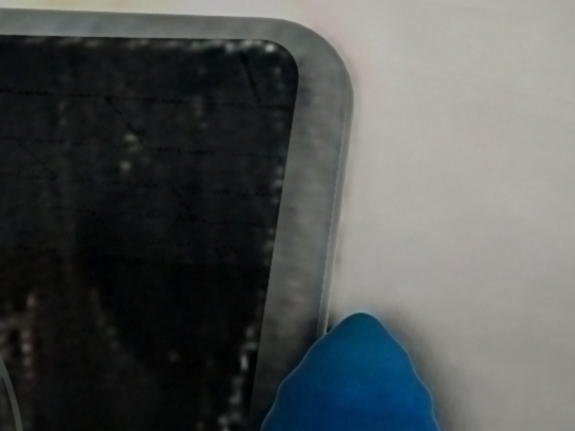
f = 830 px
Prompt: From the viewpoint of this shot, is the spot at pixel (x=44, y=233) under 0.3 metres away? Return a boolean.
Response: True

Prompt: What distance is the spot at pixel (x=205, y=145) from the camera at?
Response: About 13.4 centimetres from the camera.

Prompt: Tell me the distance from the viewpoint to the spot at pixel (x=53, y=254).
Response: Depth: 13.1 centimetres.

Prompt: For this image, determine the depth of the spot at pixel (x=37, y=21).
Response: It's 14.7 centimetres away.

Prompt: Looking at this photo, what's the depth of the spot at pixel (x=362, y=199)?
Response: Maybe 13.2 centimetres.

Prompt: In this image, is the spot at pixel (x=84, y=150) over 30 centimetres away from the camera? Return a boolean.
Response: False

